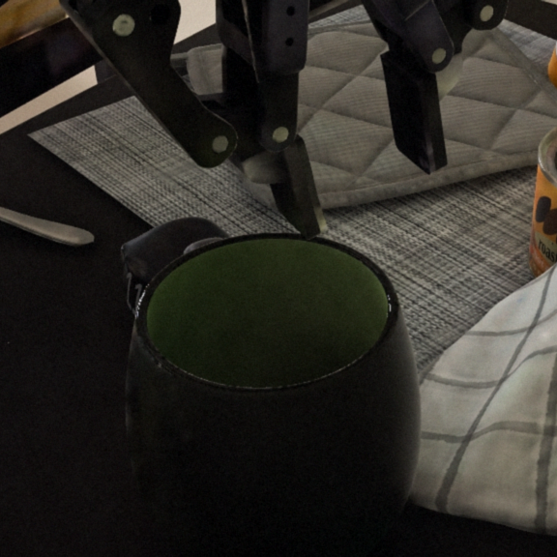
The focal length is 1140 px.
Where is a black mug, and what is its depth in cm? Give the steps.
Location: (226, 404)
Edges: (125, 394), (420, 394)
Apparent size = 420 - 125 = 295 px
True size ~ 9.9 cm
Depth = focal length * true size / apparent size = 1140 * 9.9 / 295 = 38.3 cm
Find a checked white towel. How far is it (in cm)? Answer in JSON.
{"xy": [514, 434], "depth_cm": 43.1}
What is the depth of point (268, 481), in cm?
36.1
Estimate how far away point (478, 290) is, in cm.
56.1
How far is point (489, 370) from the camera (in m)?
0.489
